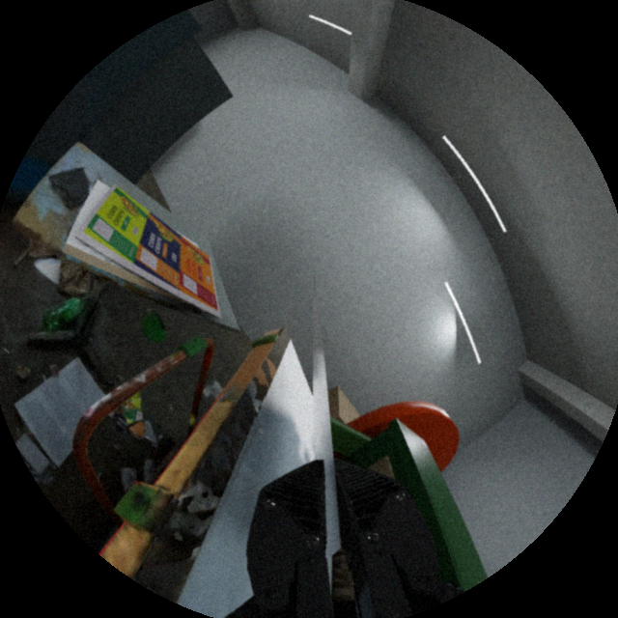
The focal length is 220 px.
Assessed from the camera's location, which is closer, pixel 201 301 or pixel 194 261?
pixel 201 301

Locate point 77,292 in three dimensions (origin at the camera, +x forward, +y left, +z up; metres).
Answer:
(0.785, 1.337, 0.098)

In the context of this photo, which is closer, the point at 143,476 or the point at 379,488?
the point at 379,488

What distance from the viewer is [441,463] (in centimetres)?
108.6

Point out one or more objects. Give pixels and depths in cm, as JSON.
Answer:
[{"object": "colourful printed sheet", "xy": [188, 268], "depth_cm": 62.4}, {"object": "red rail", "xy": [150, 376], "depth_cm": 35.6}]

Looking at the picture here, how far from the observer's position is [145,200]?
0.61 metres

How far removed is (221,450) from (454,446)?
1.52 m

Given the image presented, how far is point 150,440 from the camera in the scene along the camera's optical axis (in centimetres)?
79.4

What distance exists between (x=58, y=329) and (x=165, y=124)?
146.4 cm

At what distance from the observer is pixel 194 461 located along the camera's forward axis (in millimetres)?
207

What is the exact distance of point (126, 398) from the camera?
0.28 meters

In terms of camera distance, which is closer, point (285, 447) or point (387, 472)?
point (285, 447)

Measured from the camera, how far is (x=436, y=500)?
464mm

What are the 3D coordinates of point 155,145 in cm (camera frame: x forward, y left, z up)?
(105.7, 113.9, 121.8)

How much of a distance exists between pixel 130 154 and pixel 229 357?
192.0 centimetres

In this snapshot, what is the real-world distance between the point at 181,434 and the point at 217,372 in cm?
69.5

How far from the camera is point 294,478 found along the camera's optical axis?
8.3cm

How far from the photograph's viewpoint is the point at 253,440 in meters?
0.34
